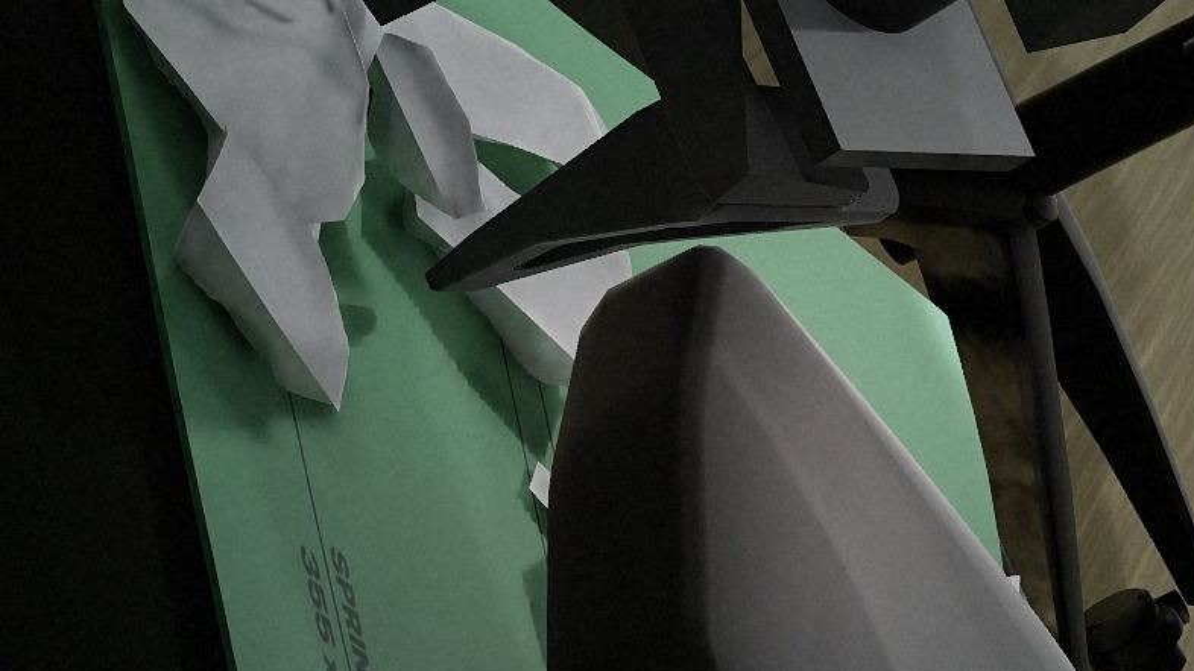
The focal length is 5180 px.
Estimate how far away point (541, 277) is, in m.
0.953
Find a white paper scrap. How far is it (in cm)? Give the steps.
Pixel: (430, 113)
Edges: (375, 152), (461, 107)
Size in pixels = sqrt((461 - 375)^2 + (152 - 107)^2) = 97 px
Actual size ≈ 1.8 cm
Depth = focal length * actual size / size in pixels = 5180 * 1.8 / 97 = 96.1 cm
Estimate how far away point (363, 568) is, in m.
0.865
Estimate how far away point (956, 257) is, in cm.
279.7
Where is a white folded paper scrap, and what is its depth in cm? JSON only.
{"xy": [248, 261], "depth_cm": 84.3}
